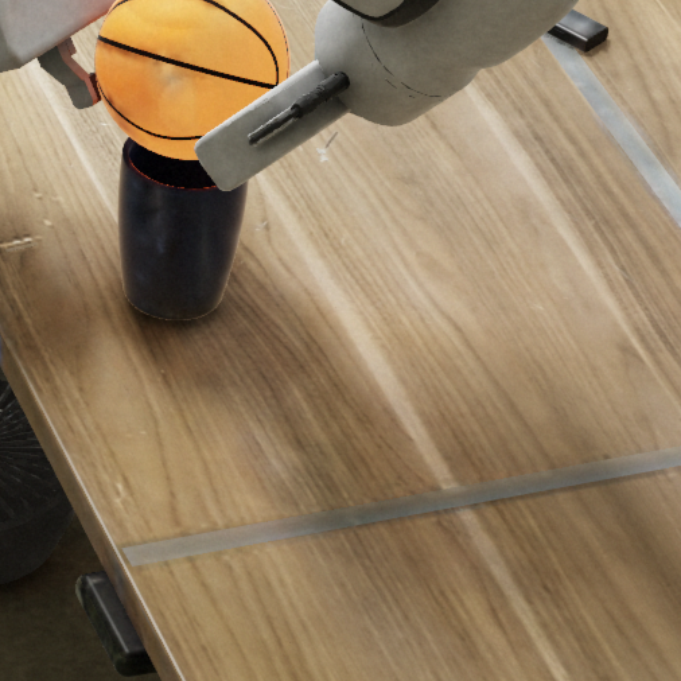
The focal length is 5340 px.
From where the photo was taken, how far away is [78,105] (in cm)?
329.1

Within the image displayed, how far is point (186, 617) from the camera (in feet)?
10.230

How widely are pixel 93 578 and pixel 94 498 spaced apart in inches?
2.02

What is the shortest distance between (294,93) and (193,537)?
273 millimetres

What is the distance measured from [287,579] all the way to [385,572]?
6.0cm

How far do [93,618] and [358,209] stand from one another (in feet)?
1.417

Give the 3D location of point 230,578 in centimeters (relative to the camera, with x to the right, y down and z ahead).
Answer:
(-6.5, 14.0, 315.2)

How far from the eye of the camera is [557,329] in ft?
11.116

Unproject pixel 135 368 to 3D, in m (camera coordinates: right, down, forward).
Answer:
(-0.127, 0.017, 3.310)

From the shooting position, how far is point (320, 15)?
3.165 meters

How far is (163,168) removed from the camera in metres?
3.359

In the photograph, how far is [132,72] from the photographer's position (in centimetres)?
322.6

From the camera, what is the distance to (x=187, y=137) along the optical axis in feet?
10.624

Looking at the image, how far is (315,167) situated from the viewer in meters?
3.508

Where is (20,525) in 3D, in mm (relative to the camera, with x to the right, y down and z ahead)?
(-266, 154, 4449)

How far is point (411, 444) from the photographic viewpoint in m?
3.274
